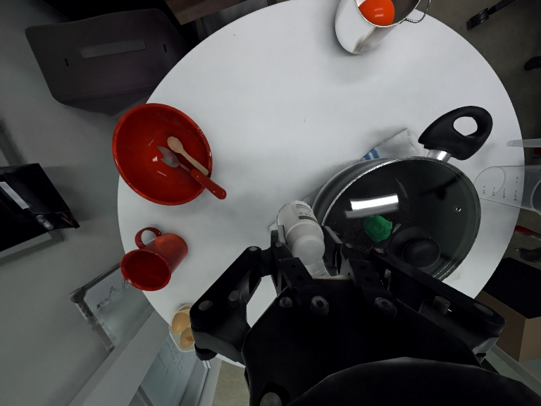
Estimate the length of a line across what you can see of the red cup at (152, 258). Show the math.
Actual span ≈ 7.6 cm
Endpoints: (136, 249), (173, 271)
Span in the image = √((173 − 136)² + (271 − 249)²) = 43 px
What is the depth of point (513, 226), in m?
0.369
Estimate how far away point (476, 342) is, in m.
0.064
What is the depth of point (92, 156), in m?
0.695
